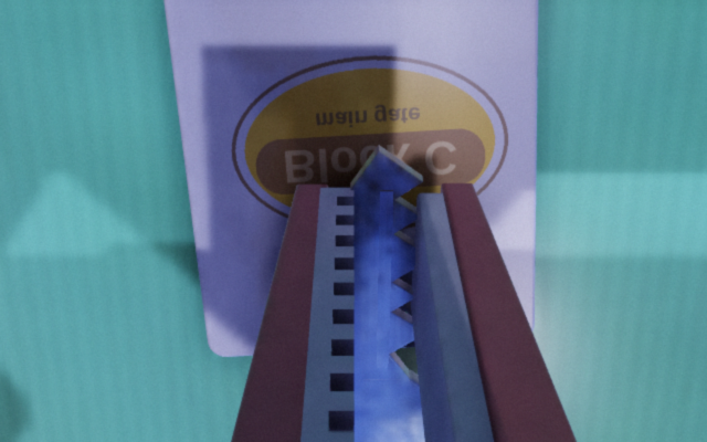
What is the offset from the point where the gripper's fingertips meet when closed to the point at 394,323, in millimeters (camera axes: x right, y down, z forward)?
(2, 10, 3)

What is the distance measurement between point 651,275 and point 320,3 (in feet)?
0.23

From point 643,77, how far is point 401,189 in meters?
0.05

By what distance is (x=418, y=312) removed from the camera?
0.271ft

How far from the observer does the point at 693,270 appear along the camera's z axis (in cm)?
11.5

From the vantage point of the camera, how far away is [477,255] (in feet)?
0.23

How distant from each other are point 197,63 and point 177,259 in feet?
0.11

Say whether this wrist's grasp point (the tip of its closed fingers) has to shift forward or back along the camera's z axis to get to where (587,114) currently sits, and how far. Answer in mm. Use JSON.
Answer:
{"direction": "forward", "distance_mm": 19}

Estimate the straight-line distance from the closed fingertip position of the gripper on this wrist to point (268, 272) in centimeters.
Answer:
2.9

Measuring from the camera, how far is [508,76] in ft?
0.34

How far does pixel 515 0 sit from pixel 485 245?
0.04 meters

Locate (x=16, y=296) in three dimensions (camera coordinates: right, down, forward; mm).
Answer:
(-57, 13, 117)

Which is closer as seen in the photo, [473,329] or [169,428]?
[473,329]

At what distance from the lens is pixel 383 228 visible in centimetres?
8.4

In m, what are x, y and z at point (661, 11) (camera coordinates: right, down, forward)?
(0.046, -0.031, 0.103)

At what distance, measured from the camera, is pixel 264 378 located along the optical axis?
0.06 metres

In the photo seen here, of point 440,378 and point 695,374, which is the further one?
point 695,374

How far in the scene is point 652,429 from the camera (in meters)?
0.12

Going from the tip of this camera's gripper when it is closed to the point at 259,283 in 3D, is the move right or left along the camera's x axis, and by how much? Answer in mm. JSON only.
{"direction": "left", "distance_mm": 19}

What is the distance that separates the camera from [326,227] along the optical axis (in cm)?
7.6

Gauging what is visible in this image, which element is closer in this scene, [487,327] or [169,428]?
[487,327]

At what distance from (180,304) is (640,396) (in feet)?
0.27

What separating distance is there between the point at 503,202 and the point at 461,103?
17 mm

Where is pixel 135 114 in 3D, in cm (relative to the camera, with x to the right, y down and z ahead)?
(-3.4, -1.7, 10.8)

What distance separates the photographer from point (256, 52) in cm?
10.2
